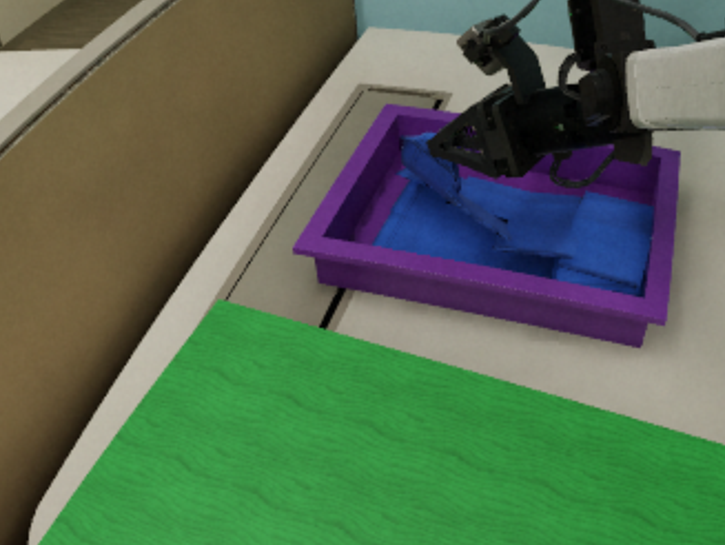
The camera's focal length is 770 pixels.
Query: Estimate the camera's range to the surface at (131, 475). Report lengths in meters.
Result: approx. 0.51 metres
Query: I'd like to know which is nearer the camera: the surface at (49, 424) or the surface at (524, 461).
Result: the surface at (524, 461)
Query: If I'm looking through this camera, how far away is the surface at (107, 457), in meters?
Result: approx. 0.52 metres
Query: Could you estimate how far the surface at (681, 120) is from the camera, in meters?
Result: approx. 0.44 metres
